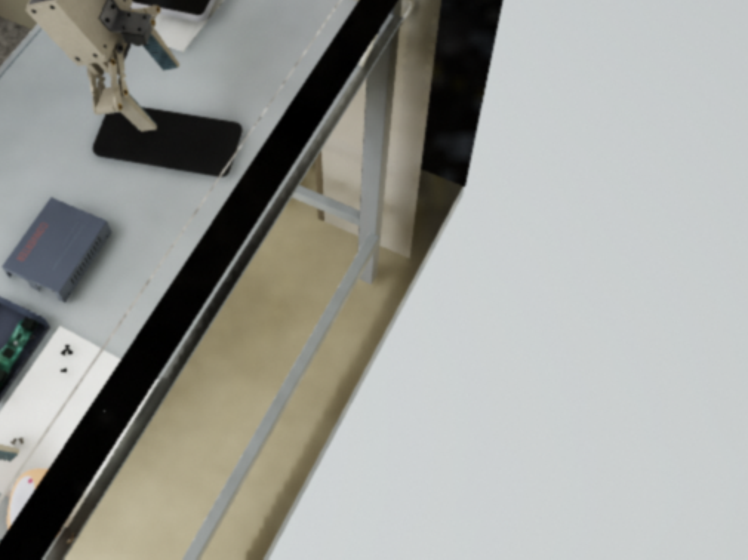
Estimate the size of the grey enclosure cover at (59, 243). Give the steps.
True size ≈ 9.9 cm
Opposite edges: (31, 287), (82, 210)
Size in the image = √((82 − 31)² + (287 − 210)²) = 92 px
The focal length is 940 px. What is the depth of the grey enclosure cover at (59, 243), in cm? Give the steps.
Distance = focal length × true size ÷ size in the image = 940 × 9.9 ÷ 92 = 101.2 cm
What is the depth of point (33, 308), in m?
0.993
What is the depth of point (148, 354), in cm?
76.3
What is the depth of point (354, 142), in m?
1.584
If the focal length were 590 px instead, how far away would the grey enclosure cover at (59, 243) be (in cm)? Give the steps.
Distance = focal length × true size ÷ size in the image = 590 × 9.9 ÷ 92 = 63.5 cm
